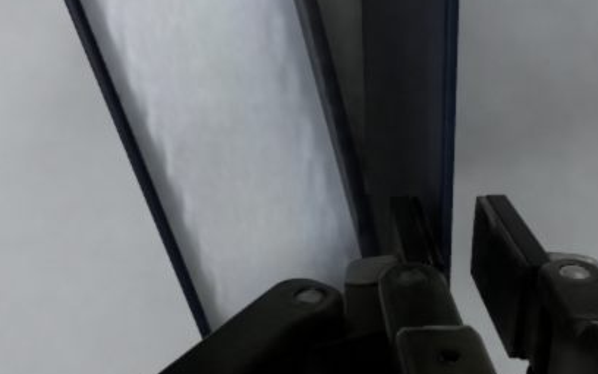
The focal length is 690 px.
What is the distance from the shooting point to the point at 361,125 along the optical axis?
0.388m

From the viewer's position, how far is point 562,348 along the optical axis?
10.9 centimetres

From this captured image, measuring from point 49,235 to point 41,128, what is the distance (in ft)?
0.220

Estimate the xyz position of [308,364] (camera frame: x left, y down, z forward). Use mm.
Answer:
(-2, 30, 114)

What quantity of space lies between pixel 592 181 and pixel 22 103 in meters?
0.325

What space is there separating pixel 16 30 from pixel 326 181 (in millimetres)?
284

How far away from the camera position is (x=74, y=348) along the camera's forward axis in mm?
449

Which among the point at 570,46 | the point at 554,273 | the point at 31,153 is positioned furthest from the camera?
the point at 31,153

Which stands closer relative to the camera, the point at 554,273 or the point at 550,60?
the point at 554,273

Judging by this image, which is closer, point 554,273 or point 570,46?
point 554,273

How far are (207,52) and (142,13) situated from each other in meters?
0.014

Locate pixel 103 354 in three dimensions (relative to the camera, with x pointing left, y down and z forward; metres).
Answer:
(0.127, 0.109, 0.450)

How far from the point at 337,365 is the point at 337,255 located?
41 mm

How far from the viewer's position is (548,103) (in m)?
0.382

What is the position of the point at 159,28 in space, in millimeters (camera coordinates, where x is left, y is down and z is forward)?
(27, -31, 137)

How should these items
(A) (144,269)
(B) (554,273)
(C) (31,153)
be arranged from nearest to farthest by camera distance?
(B) (554,273)
(C) (31,153)
(A) (144,269)

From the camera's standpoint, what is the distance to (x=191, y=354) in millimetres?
102

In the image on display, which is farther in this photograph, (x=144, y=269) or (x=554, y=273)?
(x=144, y=269)

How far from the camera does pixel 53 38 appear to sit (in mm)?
373

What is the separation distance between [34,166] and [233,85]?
295mm

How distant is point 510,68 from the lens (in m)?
0.375

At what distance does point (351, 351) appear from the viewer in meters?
0.115

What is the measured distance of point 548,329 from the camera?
12.1cm
